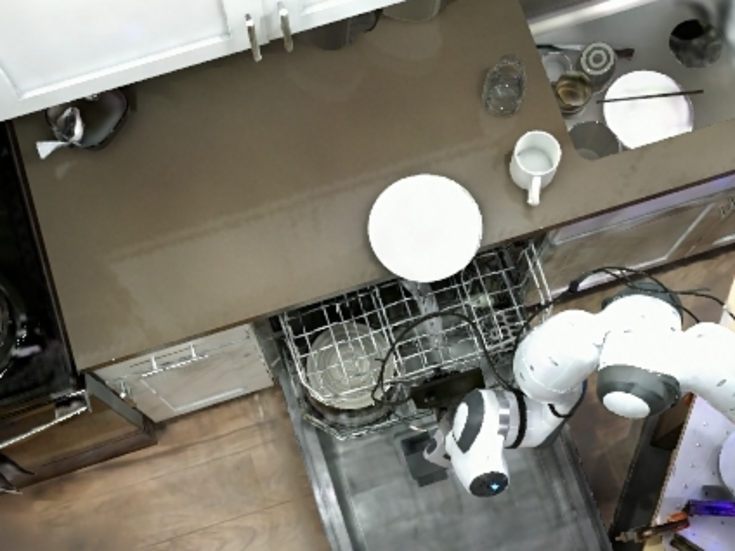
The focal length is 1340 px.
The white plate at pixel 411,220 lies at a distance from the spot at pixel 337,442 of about 0.8 m.
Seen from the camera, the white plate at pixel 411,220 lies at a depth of 2.4 m.
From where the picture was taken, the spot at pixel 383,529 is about 3.0 m away.
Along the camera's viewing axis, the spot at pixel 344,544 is 3.0 m out.
